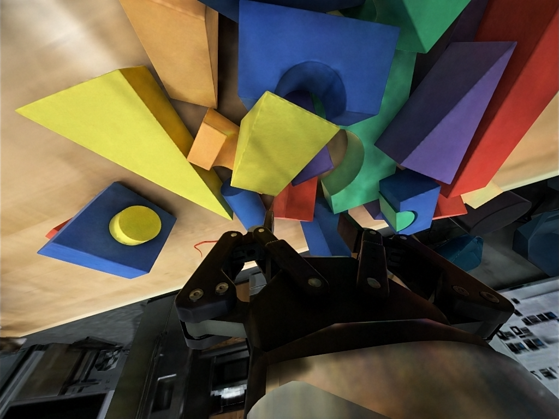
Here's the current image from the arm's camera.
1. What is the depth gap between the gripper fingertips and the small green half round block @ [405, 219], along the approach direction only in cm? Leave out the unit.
0.9
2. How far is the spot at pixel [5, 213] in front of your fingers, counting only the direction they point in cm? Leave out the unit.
2.1
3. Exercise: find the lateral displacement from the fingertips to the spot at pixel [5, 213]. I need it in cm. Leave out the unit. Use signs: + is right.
-34.0
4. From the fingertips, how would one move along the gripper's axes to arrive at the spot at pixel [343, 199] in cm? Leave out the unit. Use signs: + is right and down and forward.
5.2, -0.7, 3.6
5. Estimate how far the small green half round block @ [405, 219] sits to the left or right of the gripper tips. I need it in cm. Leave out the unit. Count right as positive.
11.4
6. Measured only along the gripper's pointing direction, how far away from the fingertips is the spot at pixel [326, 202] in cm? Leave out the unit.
7.1
